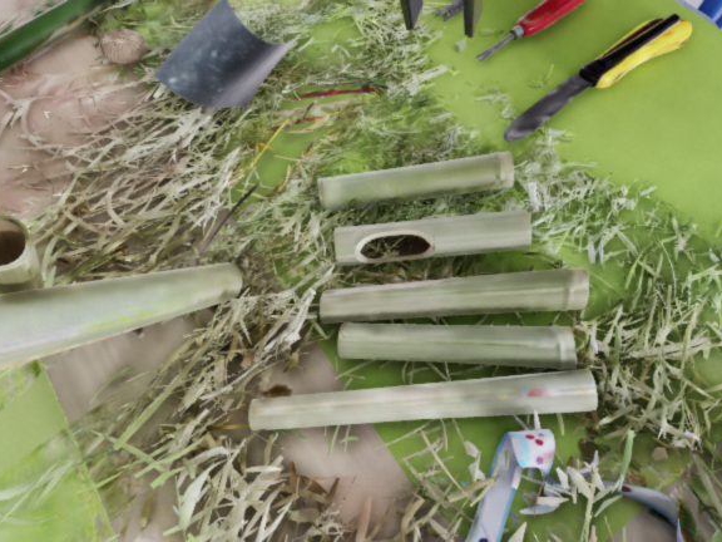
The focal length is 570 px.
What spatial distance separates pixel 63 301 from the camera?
14.02 inches

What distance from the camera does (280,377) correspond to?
0.491 meters

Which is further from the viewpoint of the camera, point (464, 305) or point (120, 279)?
point (464, 305)

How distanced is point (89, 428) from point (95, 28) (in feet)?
1.664

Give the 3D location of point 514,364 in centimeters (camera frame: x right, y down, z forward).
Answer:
(12.2, 7.4, 45.3)

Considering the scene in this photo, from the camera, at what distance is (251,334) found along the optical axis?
1.633ft

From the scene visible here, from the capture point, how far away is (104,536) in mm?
449

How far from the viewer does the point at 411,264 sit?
520mm

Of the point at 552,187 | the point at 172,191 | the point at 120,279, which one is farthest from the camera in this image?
the point at 172,191

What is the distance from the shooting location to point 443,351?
457 mm

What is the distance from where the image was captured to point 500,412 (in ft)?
1.430

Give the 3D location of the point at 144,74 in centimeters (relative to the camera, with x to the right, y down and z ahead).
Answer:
(-25.4, -23.1, 66.8)

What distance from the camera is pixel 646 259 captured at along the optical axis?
0.483 meters

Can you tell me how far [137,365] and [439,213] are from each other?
1.012 ft

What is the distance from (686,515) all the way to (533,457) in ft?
0.404

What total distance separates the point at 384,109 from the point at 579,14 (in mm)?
242

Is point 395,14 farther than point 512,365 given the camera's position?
Yes
